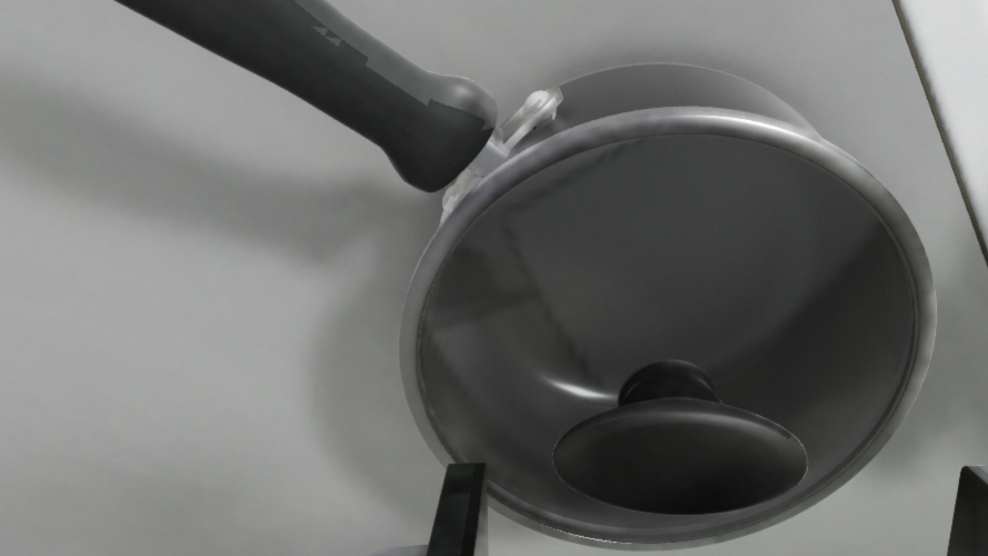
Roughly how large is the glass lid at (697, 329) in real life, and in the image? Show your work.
True span ~ 15.1 cm
Opposite edges: (400, 329), (935, 329)
Span in pixels = 935 - 400 = 535 px
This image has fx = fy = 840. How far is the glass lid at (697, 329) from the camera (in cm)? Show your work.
Depth = focal length * true span / span in pixels = 840 * 15.1 / 535 = 23.7 cm
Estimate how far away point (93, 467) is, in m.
0.382
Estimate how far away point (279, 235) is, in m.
0.312
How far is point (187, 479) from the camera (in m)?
0.385
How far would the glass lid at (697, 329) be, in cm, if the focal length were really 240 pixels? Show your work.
Depth = focal length * true span / span in pixels = 240 * 15.1 / 535 = 6.8 cm
